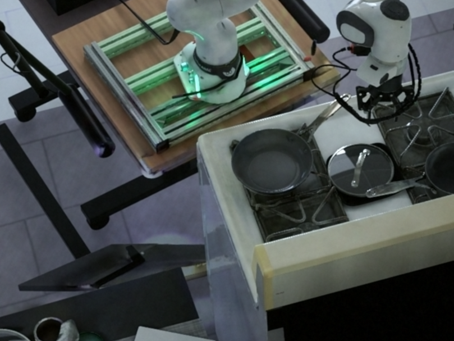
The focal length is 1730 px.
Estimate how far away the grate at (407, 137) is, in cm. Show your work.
Actual size ≈ 9.2 cm
Opposite edges: (388, 147), (420, 132)
Size in the image = √((420 - 388)² + (147 - 132)²) = 35 px
Distance = focal length · actual size / size in the image = 1730 · 9.2 / 35 = 454.7 cm
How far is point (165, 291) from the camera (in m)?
4.452
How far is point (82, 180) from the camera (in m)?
5.629
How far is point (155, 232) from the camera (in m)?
5.480
